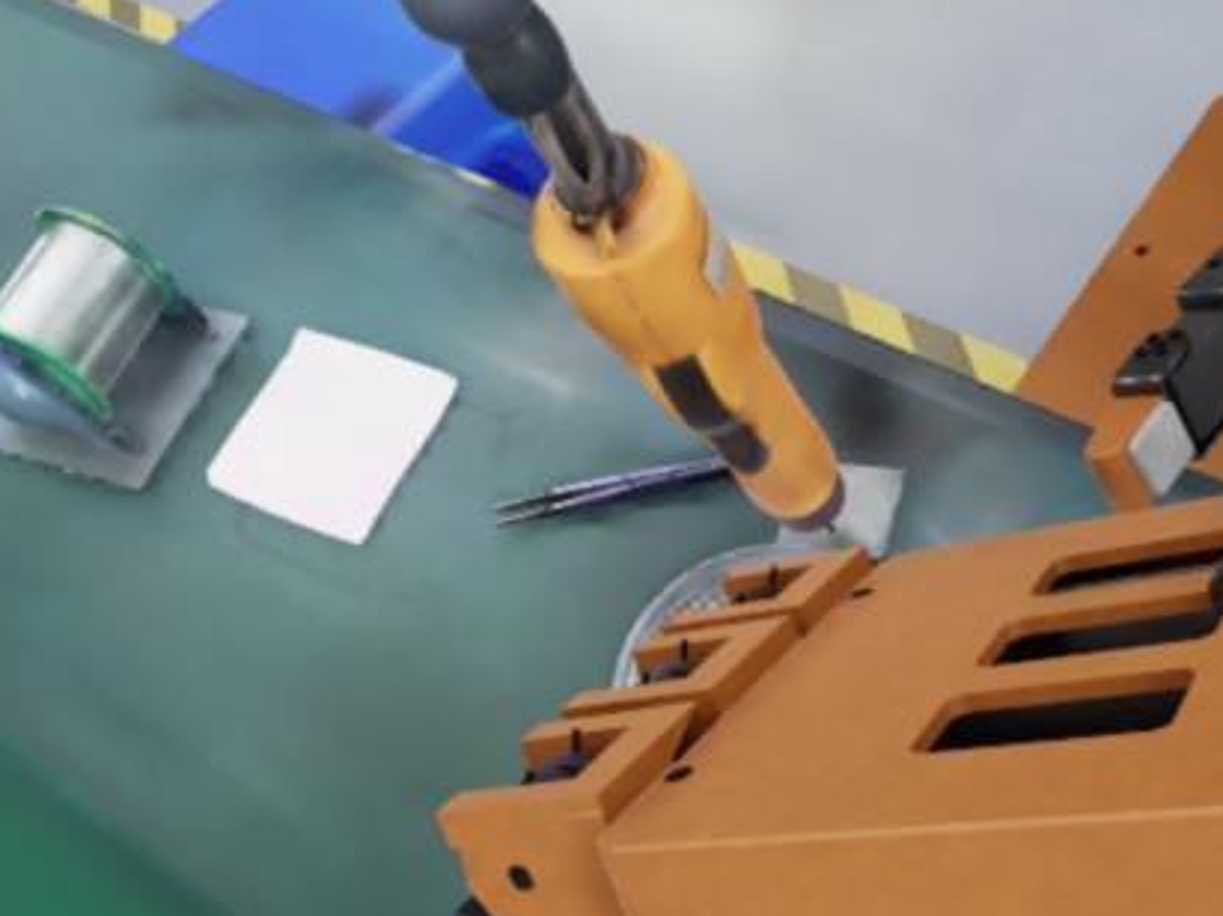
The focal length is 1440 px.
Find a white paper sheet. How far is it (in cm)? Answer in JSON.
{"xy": [313, 462], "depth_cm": 62.7}
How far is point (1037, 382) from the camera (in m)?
1.058
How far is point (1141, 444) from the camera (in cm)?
45.5
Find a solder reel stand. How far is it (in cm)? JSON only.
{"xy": [84, 346], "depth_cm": 61.9}
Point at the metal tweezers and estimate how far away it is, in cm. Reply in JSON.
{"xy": [671, 477], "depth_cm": 57.0}
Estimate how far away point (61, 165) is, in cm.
76.4
